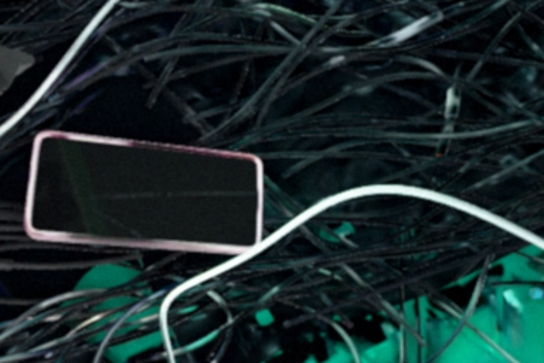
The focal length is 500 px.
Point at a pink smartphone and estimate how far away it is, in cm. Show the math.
Pixel: (173, 190)
Edges: (29, 183), (261, 207)
Span in the image = √((261 − 29)² + (207 − 183)²) = 233 px
Physical span ≈ 16.3 cm
Distance from the camera = focal length × physical span / span in the image = 500 × 16.3 / 233 = 35.0 cm
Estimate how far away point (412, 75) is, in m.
0.424
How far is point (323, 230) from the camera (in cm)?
41.6
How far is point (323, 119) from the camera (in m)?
0.413
